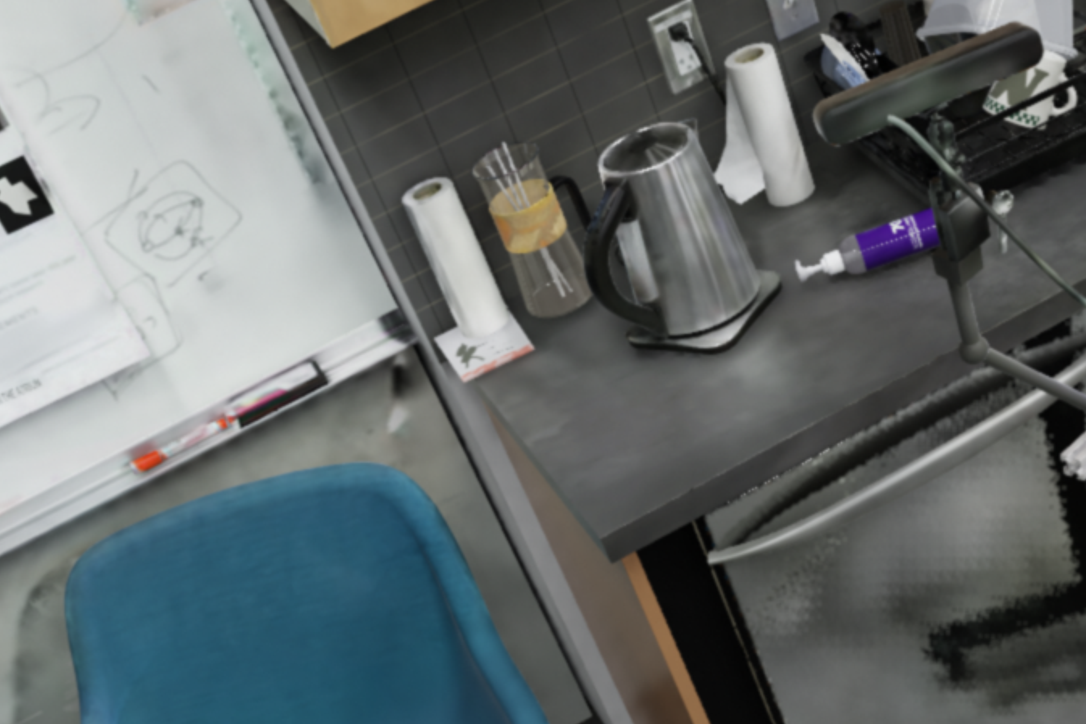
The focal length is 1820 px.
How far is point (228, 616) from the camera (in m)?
2.555
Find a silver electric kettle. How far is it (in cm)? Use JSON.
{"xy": [644, 166], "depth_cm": 212.1}
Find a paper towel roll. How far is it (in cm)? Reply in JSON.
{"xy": [743, 166], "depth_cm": 243.1}
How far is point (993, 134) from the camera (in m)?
2.402
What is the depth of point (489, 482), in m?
2.762
